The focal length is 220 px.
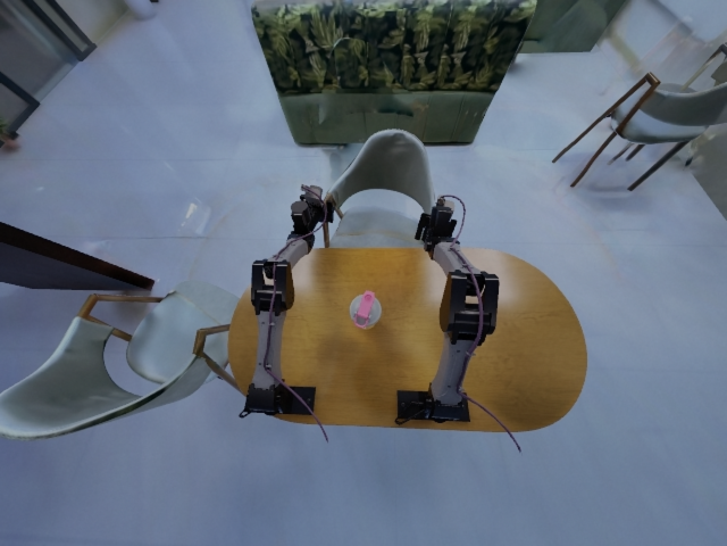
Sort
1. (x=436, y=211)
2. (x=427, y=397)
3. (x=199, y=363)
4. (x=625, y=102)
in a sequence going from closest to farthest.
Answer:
(x=427, y=397), (x=436, y=211), (x=199, y=363), (x=625, y=102)

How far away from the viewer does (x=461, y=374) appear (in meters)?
0.47

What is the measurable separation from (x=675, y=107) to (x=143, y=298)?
285.7 centimetres

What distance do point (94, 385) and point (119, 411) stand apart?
0.27m

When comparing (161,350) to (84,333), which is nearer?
(84,333)

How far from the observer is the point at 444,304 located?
17.71 inches

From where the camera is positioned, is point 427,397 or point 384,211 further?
point 384,211

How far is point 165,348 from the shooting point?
0.91m

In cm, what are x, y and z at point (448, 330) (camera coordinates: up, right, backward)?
(-11.4, 16.9, -43.1)

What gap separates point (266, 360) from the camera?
0.54 metres

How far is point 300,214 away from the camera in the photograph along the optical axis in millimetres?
701

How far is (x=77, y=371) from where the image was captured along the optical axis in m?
0.71

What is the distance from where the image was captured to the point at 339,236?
1101 mm

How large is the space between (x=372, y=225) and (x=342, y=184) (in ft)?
0.82

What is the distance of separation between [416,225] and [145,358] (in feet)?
4.35

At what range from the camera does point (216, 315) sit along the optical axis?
0.96 metres

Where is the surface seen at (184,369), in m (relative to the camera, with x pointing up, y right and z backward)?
(-0.302, -0.564, -0.681)

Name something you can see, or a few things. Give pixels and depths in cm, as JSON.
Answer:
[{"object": "armchair", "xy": [673, 112], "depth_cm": 120.0}]
